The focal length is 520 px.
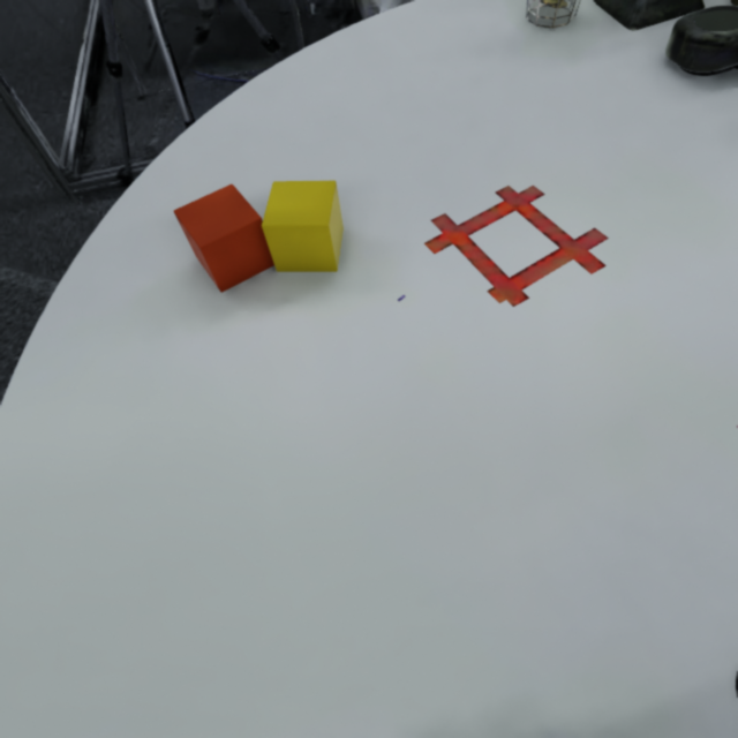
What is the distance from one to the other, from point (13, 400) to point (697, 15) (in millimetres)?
699

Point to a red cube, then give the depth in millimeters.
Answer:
(217, 225), 382 millimeters

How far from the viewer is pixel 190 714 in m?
0.264

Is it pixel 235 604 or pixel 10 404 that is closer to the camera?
pixel 235 604

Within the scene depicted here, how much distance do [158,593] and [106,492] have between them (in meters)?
0.076

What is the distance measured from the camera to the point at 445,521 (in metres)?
0.306

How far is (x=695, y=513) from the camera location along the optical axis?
298 millimetres

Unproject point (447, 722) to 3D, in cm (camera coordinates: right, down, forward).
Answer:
(3.8, 17.2, 25.4)

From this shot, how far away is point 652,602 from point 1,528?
0.379 m

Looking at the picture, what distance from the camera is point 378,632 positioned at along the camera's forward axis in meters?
0.277

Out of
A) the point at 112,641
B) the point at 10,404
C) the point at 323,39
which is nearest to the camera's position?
the point at 112,641

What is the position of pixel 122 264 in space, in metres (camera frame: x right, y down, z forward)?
(-0.206, -0.087, 0.439)

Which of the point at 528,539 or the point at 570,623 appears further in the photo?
the point at 528,539

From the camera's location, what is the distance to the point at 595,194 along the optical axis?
44.1 centimetres

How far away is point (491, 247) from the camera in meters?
0.418

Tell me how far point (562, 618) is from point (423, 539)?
8.2 centimetres

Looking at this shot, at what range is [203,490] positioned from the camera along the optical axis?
12.87 inches

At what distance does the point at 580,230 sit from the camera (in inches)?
16.56

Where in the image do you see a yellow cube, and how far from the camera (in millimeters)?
(309, 228), 378 millimeters
